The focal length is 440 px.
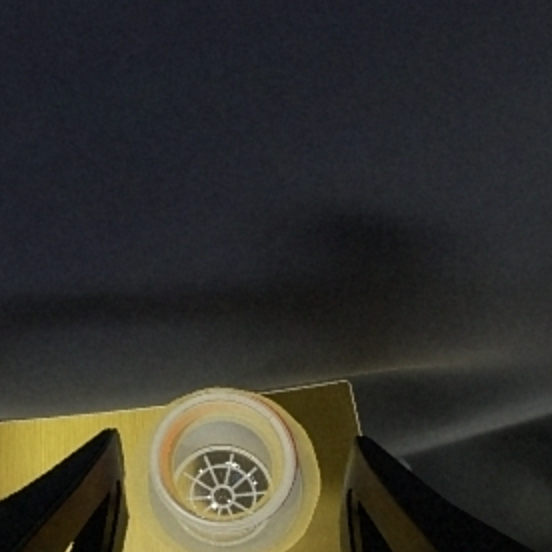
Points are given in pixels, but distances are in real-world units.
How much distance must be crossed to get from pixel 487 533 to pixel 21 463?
31.1 cm

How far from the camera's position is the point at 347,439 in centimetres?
29.4

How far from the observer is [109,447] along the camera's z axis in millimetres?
80

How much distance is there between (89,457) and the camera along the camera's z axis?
74 millimetres

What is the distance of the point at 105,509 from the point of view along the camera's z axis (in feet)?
0.26

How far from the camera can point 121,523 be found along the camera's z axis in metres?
0.08

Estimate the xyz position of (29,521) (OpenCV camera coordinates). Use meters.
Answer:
(-0.034, 0.034, 0.048)

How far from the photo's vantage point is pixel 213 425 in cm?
19.3

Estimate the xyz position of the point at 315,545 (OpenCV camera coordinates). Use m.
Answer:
(0.029, 0.177, 0.256)

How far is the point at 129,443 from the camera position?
276 mm

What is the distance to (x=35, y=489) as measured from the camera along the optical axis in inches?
2.27

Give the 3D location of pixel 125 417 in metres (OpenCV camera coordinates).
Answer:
(-0.105, 0.097, 0.285)

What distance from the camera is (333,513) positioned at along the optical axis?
268mm
